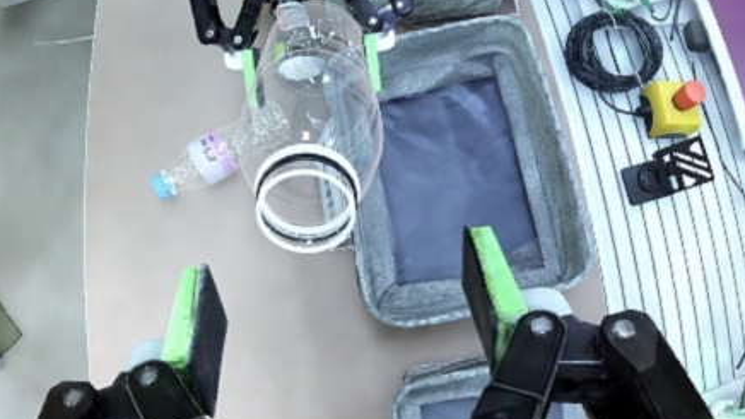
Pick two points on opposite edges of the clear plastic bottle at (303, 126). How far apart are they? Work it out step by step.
True size ~ 6.7 cm
Endpoints: (239, 126), (382, 126)
Apparent size = 382 - 239 = 143 px
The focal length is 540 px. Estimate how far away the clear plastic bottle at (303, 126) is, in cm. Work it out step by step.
Distance = focal length * true size / apparent size = 540 * 6.7 / 143 = 25.3 cm
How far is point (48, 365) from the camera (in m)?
1.398
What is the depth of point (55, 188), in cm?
156.8
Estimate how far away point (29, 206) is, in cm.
155.9
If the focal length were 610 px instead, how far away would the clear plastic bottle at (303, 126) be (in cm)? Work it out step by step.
Distance = focal length * true size / apparent size = 610 * 6.7 / 143 = 28.6 cm
